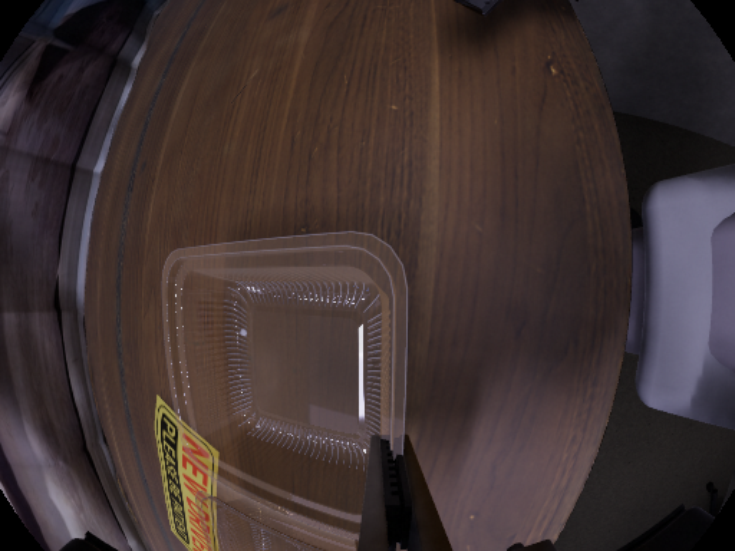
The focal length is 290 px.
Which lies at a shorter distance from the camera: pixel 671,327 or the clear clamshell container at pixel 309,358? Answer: The clear clamshell container at pixel 309,358.
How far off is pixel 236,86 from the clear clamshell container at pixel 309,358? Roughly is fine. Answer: 24 centimetres.
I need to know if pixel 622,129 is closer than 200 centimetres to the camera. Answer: Yep.
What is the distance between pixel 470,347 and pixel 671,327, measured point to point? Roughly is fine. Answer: 33 centimetres.
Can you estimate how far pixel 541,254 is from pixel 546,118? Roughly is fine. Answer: 8 centimetres.
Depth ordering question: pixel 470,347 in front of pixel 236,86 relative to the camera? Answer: Yep.
